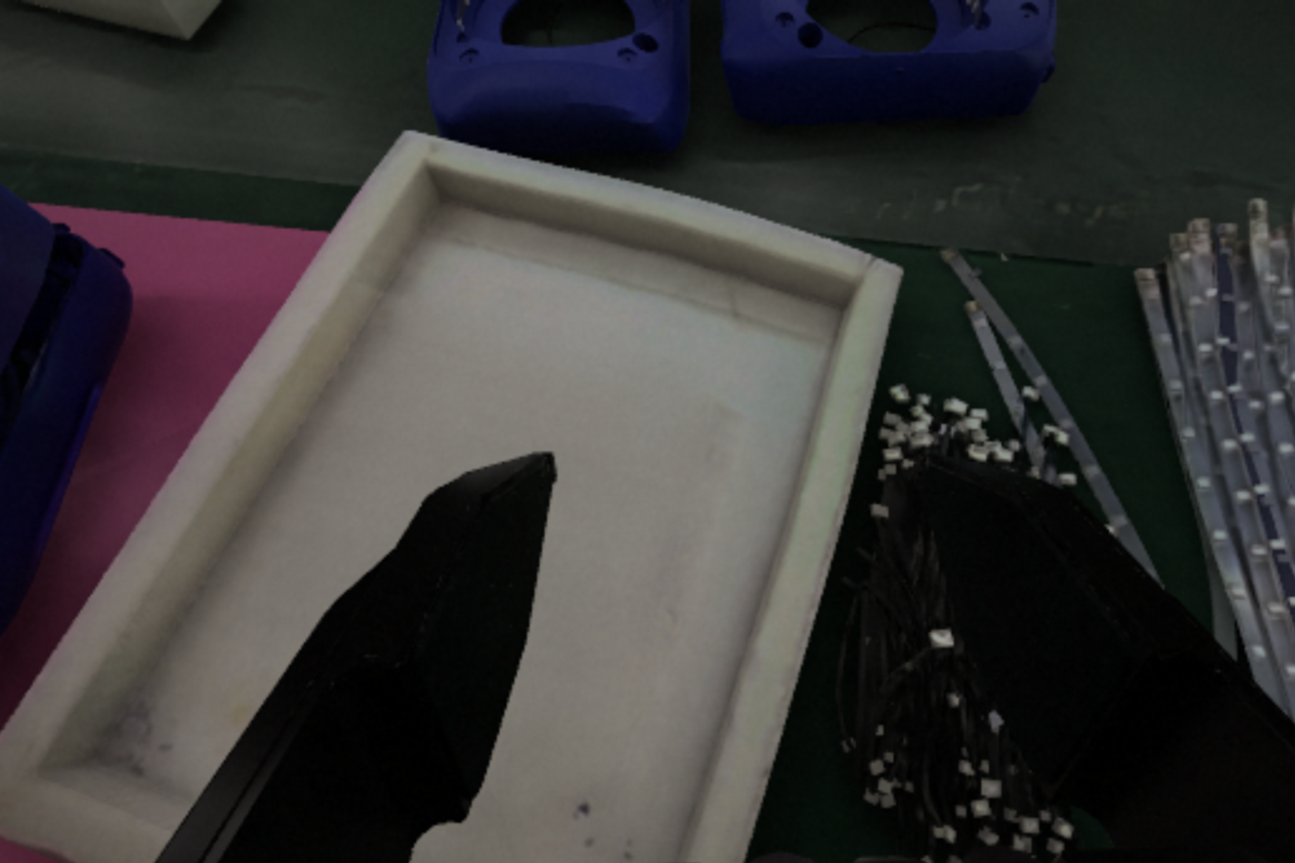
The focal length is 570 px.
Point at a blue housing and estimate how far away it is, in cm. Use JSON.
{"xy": [513, 104], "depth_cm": 34.9}
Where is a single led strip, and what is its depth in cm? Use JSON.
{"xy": [1045, 387], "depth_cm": 32.2}
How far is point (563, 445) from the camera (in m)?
0.288
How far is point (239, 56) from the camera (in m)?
0.428
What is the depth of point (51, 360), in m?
0.266
